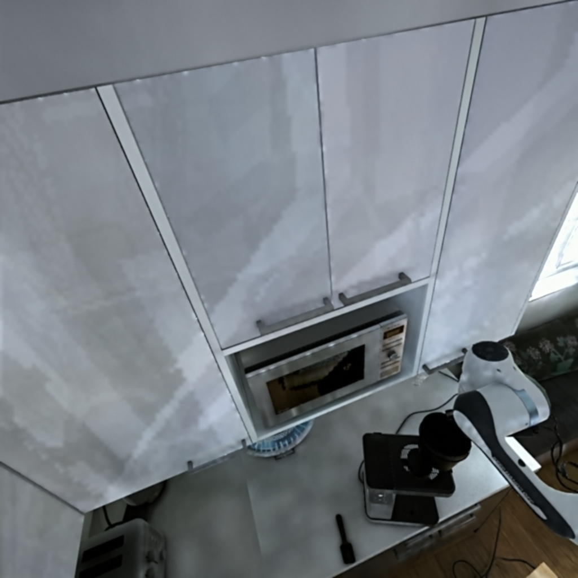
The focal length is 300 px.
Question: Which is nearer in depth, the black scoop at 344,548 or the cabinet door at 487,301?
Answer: the cabinet door

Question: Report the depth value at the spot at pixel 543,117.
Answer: 621 millimetres

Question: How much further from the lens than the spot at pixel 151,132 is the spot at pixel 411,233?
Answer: 259 millimetres

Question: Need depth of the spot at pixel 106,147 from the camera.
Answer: 410 millimetres

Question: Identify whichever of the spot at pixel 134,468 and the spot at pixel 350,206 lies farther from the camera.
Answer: the spot at pixel 134,468

